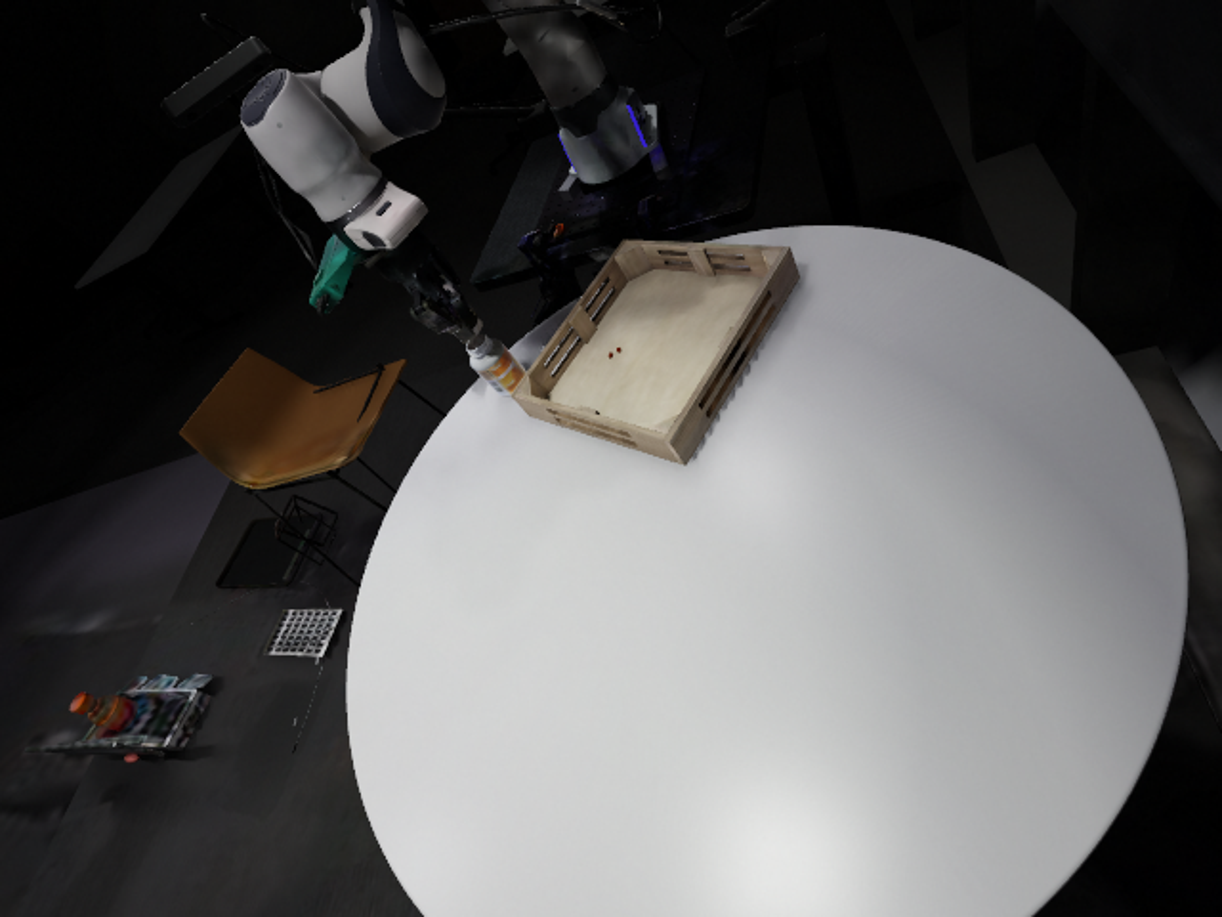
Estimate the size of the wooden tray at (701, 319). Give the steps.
Real size ≈ 30.7 cm
Opposite edges: (594, 437), (712, 242)
Size in the image = √((712 − 594)² + (437 − 242)²) = 228 px
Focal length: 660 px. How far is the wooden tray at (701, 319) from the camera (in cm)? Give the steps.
Distance from the camera = focal length × real size ÷ size in the image = 660 × 30.7 ÷ 228 = 88.9 cm
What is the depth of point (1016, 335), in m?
0.659
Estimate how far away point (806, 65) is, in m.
1.285
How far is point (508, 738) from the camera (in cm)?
67.7
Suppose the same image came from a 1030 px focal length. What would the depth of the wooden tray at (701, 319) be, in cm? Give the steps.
Distance from the camera = focal length × real size ÷ size in the image = 1030 × 30.7 ÷ 228 = 138.7 cm
